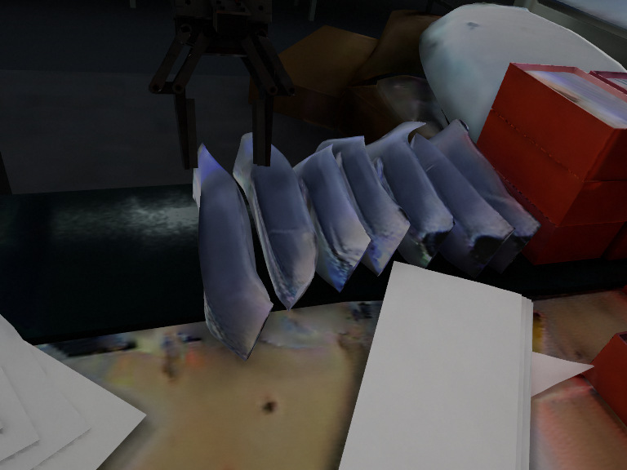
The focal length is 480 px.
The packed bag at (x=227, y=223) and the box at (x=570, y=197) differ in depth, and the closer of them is the packed bag.
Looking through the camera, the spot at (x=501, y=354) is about 45.1 cm away.
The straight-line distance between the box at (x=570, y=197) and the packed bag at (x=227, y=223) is 38.1 cm.
